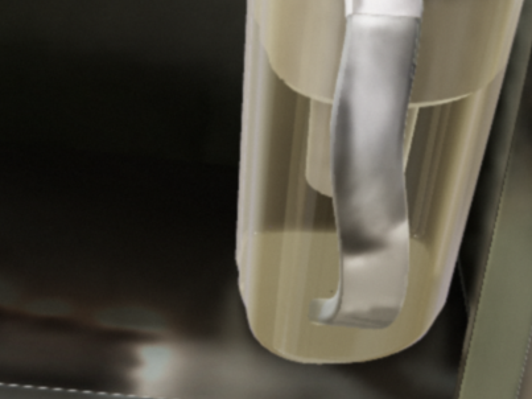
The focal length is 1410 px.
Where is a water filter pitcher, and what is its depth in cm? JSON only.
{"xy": [372, 106], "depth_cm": 60.9}
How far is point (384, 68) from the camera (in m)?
0.61
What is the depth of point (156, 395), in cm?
68.5
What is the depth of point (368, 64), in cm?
60.9
